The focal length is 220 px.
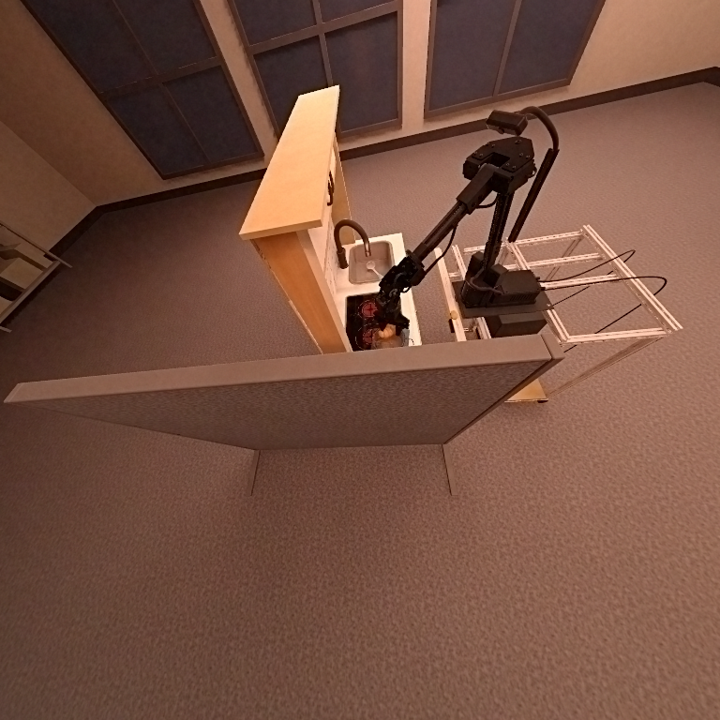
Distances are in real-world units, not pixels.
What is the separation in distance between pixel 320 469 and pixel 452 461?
2.189 feet

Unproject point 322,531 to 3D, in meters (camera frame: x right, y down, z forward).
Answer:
(-0.172, 0.794, 1.000)

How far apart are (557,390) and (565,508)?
19.30 inches

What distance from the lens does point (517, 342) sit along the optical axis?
32.1 centimetres

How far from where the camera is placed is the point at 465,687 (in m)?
0.729

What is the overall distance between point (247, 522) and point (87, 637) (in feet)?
2.587

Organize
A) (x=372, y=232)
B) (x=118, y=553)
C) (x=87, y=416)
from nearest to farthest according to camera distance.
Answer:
(x=87, y=416)
(x=118, y=553)
(x=372, y=232)

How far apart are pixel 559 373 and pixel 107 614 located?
2.485 meters

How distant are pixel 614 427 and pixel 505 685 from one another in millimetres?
1085

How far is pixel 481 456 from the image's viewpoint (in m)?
1.039

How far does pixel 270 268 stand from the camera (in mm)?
351

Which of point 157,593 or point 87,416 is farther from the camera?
point 157,593

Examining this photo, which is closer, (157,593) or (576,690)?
(576,690)

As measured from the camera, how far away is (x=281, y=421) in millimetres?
619

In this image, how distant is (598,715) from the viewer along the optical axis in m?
0.664

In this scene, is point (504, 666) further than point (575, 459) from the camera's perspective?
No

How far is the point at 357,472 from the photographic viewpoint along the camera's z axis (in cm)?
109.1

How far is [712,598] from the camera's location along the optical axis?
0.733 metres

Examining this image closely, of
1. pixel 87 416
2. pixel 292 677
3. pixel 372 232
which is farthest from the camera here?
pixel 372 232

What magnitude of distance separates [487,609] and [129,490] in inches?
73.18

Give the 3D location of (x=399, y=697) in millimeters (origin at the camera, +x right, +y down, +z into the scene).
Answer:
(137, 1161, 742)

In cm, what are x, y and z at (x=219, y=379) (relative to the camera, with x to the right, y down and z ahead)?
(-24.7, 3.4, 37.9)

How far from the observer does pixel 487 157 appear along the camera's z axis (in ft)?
1.202
